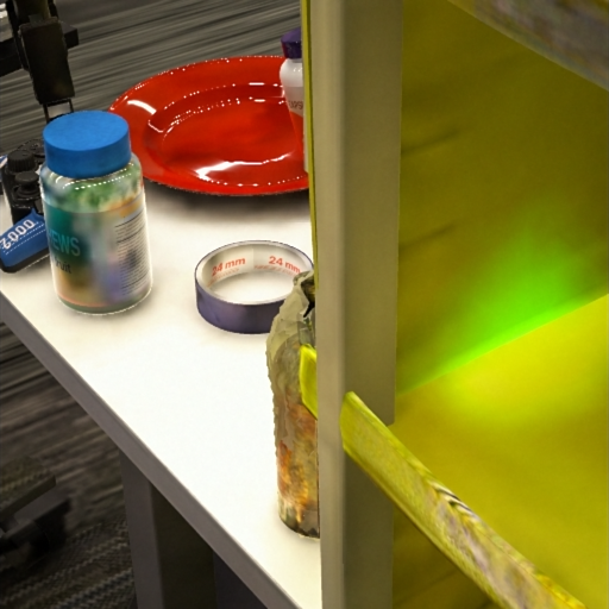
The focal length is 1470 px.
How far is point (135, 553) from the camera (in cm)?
116.1
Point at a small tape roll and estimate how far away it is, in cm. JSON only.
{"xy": [246, 257], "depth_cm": 109.7}
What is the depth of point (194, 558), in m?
1.142
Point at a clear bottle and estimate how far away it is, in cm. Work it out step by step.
Location: (81, 251)
Opposite edges: (47, 240), (147, 229)
Apparent span = sqrt((147 - 47)**2 + (240 - 229)**2) = 101 px
Physical span ~ 7.1 cm
Depth = focal length * physical span / apparent span = 1470 * 7.1 / 101 = 103.3 cm
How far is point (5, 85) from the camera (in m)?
3.063
